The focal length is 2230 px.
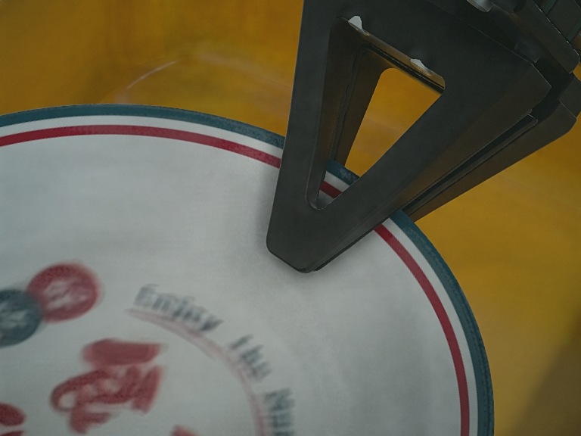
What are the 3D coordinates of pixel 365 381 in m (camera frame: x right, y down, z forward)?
(0.018, 0.040, 0.549)

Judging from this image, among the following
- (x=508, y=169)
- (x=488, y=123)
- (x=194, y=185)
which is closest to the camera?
(x=488, y=123)

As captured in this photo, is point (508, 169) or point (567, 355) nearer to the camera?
point (567, 355)

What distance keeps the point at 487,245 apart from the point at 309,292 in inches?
5.96

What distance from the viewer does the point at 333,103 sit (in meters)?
0.573

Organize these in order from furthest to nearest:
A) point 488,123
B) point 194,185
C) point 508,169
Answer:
1. point 508,169
2. point 194,185
3. point 488,123

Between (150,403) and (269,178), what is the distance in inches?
2.77

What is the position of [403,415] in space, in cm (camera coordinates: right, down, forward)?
(2.7, 4.8, 53.7)

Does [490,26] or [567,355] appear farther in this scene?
[567,355]

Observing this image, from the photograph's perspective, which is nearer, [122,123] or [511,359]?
[122,123]

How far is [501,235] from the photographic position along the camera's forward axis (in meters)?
0.711

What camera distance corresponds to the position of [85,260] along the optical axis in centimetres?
58.2

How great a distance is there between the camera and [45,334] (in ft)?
1.859

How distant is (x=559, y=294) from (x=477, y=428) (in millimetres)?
180

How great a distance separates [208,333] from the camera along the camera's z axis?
0.565m

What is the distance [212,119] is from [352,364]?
0.262 ft

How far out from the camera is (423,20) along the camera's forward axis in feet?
1.802

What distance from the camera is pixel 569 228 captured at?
0.713 metres

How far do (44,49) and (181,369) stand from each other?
0.575 feet

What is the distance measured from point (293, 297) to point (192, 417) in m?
0.043

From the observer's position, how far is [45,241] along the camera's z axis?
1.918 ft

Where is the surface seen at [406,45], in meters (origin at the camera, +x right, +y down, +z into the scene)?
(0.029, -0.043, 0.552)

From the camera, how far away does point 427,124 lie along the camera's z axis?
0.550 metres
